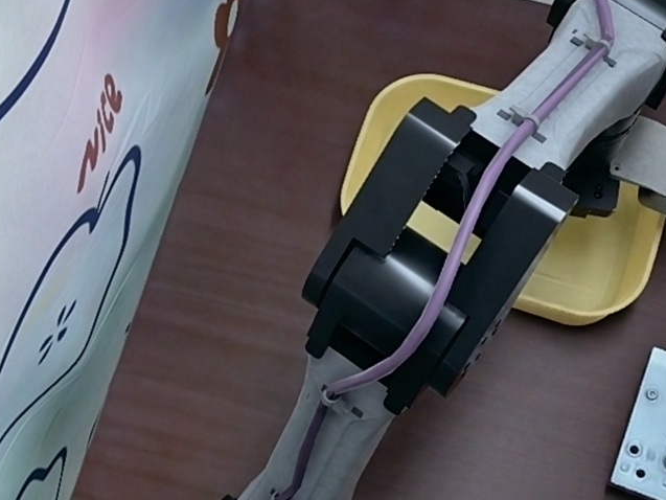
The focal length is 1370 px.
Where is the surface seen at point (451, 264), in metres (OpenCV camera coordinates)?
(0.054, 0.007, 0.637)

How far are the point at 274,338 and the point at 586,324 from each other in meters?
0.245

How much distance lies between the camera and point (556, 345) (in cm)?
108.2

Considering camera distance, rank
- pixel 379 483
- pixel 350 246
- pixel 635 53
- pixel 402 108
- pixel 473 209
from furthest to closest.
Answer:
pixel 402 108, pixel 379 483, pixel 635 53, pixel 350 246, pixel 473 209

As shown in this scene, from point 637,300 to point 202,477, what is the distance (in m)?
0.369

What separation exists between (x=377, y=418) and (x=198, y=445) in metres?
0.349

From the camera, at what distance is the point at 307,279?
69.5 centimetres

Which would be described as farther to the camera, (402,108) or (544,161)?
(402,108)

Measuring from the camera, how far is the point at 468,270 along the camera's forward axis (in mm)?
664

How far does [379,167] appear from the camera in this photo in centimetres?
67.1

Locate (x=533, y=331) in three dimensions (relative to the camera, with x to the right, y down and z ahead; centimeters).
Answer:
(15.7, 6.4, 108.6)

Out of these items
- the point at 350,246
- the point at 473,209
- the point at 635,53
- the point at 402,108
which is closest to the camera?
the point at 473,209

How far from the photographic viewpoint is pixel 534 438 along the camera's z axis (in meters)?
1.057

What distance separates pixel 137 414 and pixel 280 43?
1.120ft

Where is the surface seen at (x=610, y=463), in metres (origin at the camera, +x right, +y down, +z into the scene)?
(0.210, 0.162, 1.051)

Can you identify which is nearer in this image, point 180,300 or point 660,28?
point 660,28

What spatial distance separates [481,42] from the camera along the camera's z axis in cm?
117.2

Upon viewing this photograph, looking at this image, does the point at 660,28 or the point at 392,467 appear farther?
the point at 392,467

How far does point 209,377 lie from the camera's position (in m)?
1.070

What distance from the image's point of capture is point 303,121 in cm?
114.5

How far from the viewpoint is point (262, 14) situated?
1179 millimetres

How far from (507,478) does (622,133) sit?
11.26 inches

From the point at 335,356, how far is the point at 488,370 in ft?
1.233
